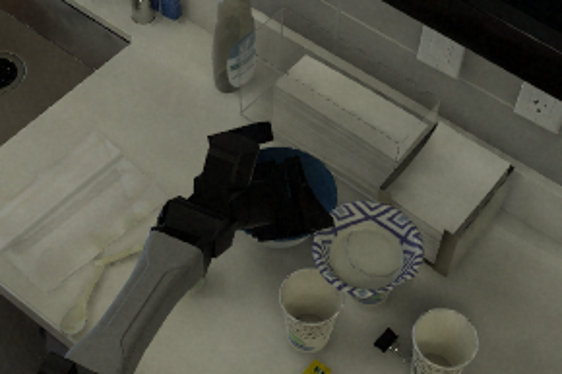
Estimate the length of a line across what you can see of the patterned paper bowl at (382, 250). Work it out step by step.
Actual size ~ 15.1 cm
Opposite edges: (319, 271), (414, 223)
Apparent size = sqrt((414 - 319)**2 + (271 - 223)**2) = 106 px
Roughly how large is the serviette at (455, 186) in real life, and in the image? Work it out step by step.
Actual size ~ 12.4 cm
Opposite edges: (416, 155), (478, 204)
Apparent size = sqrt((478 - 416)**2 + (204 - 155)**2) = 79 px
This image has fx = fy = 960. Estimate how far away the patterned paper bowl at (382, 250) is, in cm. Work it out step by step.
Distance from the camera = focal length * actual size / apparent size = 960 * 15.1 / 106 = 136.8 cm
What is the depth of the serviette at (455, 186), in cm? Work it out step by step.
Distance from the camera = focal length * actual size / apparent size = 960 * 12.4 / 79 = 150.7 cm
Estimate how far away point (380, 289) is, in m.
1.26
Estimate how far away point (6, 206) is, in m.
1.49
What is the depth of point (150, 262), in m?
1.03
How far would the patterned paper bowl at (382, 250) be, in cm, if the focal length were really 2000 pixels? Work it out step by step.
Distance from the camera = focal length * actual size / apparent size = 2000 * 15.1 / 106 = 284.9 cm
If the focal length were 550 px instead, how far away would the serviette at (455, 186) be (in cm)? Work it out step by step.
Distance from the camera = focal length * actual size / apparent size = 550 * 12.4 / 79 = 86.3 cm
